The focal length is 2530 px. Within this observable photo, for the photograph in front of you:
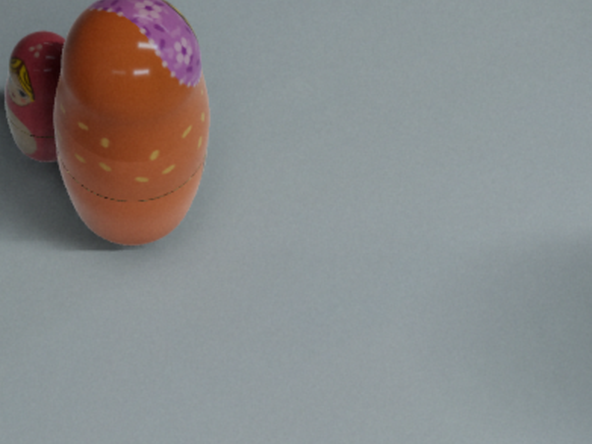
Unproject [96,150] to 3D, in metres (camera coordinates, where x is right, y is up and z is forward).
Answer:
(-0.052, 0.019, 0.662)

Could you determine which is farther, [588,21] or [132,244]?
[588,21]

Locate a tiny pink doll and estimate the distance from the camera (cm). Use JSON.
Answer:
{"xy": [46, 147], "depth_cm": 71.3}

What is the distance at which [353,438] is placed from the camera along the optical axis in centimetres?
69.0

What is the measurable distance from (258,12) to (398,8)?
4.2cm

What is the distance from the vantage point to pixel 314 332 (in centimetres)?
70.4

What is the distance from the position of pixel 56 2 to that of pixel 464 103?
0.409 ft

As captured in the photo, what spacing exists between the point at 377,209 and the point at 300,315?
4.1 centimetres

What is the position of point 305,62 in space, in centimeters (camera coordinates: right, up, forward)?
(0.3, 4.7, 74.6)

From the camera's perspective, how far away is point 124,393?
692 millimetres

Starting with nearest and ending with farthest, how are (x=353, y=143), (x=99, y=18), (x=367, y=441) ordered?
(x=99, y=18), (x=367, y=441), (x=353, y=143)

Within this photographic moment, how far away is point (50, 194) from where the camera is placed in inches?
28.37

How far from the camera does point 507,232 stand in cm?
72.3

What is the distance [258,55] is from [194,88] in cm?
9.5

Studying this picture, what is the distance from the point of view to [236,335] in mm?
703

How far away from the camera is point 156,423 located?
2.259ft

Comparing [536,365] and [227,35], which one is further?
[227,35]

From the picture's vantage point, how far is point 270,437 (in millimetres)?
688

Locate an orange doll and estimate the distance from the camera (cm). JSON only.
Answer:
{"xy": [112, 144], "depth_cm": 65.8}
